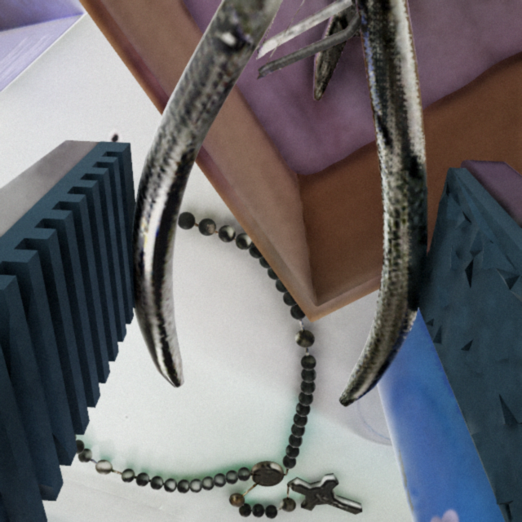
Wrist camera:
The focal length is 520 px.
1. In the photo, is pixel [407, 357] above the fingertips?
No.
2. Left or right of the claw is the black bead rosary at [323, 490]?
Right.
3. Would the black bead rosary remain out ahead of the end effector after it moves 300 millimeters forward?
No.
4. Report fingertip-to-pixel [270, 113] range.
About 100 millimeters.
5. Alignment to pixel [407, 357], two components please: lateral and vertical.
Right: 54 millimeters, down: 106 millimeters.
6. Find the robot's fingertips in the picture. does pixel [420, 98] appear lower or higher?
Higher.
